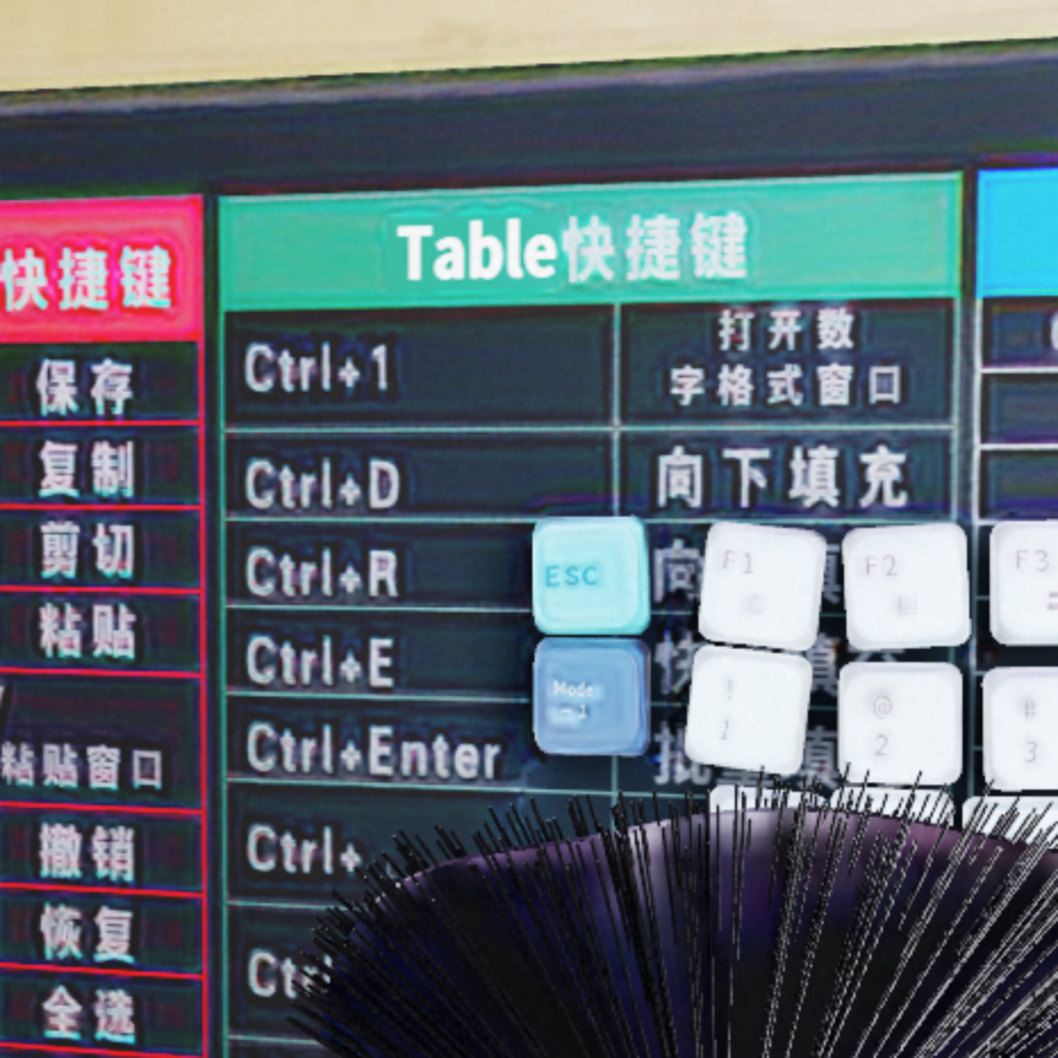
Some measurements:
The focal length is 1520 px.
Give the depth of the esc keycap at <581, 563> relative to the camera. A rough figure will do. The esc keycap at <581, 563> lies at roughly 22 centimeters from the camera.
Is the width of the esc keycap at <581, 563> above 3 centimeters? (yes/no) No
